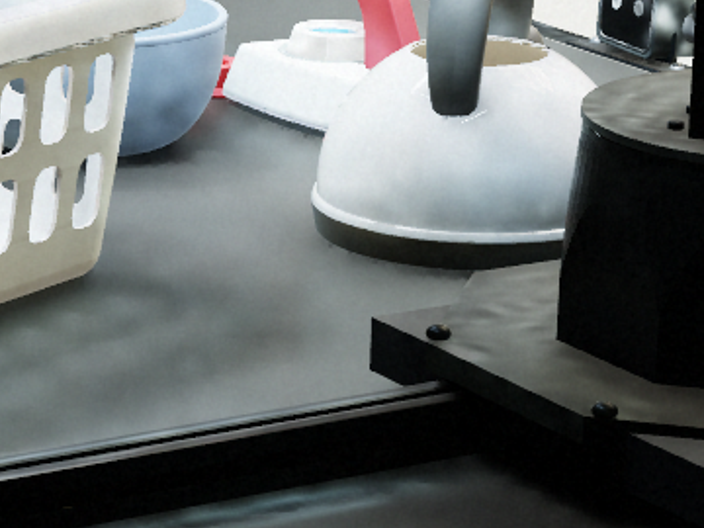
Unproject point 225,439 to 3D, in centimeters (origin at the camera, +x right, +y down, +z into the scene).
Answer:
(-3.8, 5.3, 123.0)

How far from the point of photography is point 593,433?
121.7 centimetres

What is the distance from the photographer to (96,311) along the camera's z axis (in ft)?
4.68

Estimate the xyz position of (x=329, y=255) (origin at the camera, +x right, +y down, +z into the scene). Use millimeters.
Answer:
(-8, -3, 1507)

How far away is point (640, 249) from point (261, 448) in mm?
132

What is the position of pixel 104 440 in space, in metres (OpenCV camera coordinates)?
(-0.075, 0.054, 1.224)

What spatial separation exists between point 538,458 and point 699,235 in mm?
98

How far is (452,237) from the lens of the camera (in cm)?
148.4

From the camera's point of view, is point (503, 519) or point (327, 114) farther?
point (327, 114)

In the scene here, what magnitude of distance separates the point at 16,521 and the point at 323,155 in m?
0.37

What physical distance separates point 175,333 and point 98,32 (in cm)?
10.8

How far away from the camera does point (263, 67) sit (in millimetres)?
1712

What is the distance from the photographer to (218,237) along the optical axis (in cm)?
152.7

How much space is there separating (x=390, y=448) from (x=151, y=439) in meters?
0.08

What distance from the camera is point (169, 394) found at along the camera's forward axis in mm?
1334

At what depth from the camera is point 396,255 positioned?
4.905 feet

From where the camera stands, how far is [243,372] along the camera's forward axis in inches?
53.56

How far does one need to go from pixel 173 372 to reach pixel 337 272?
142 mm

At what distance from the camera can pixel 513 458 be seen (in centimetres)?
128.4
